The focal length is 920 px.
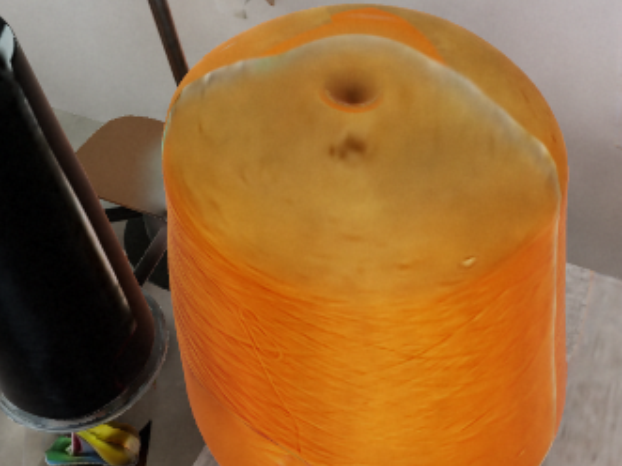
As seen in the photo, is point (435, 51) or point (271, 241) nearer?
point (271, 241)

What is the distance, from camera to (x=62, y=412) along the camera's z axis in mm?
404

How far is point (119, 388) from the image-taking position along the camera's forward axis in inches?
16.08

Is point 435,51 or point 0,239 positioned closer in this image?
point 435,51

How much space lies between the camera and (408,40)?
0.965ft

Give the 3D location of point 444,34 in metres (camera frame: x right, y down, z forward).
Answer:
(0.044, -0.065, 0.299)

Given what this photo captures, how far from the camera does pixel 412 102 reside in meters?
0.276

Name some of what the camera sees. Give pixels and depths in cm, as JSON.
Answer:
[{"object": "folded multicoloured scrap", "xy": [89, 450], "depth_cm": 42.0}, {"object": "large orange yarn cone", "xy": [416, 303], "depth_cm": 26.0}, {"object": "tall black thread cone", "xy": [57, 310], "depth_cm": 36.1}]

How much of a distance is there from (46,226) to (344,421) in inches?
5.03

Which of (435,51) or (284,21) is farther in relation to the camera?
(284,21)

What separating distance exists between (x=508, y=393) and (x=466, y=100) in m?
0.101

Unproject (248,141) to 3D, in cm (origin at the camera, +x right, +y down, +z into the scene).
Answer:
(-1.8, -2.7, 27.6)

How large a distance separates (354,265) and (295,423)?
77 millimetres

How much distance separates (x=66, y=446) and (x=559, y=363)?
229mm

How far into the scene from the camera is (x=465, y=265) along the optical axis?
0.258 metres

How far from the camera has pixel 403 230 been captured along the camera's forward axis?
0.841ft

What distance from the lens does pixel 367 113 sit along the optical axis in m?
0.275

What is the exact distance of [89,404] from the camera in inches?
15.90
